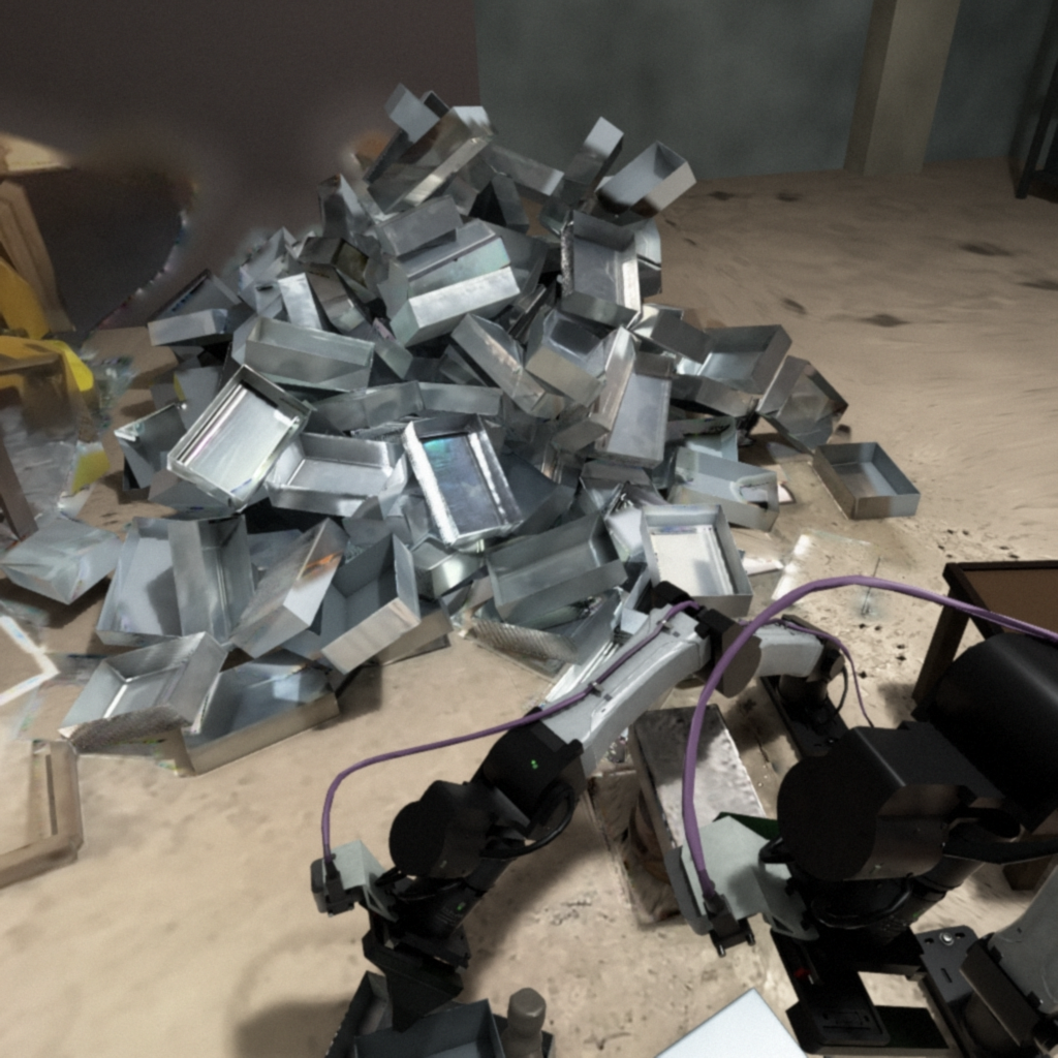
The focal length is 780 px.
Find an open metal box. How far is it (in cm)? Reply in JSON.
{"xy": [128, 694], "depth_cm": 116.8}
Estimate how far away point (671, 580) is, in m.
1.185
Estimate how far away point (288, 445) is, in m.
1.291
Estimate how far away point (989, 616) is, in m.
0.415
